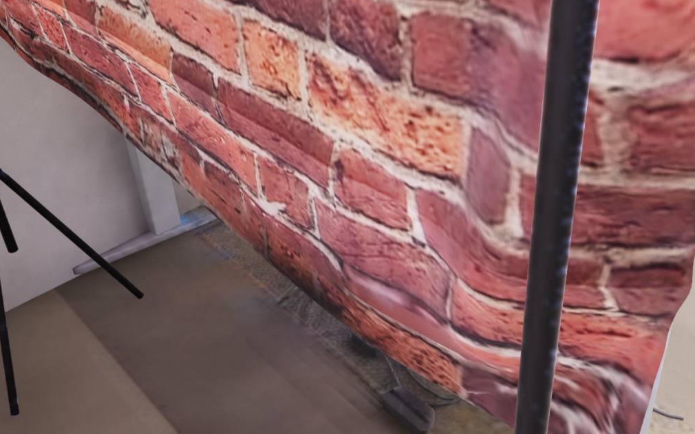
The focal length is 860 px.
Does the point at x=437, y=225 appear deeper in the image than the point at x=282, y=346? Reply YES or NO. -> NO
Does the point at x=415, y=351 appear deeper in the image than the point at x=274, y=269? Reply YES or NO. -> NO
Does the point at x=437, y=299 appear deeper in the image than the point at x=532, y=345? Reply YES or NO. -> YES
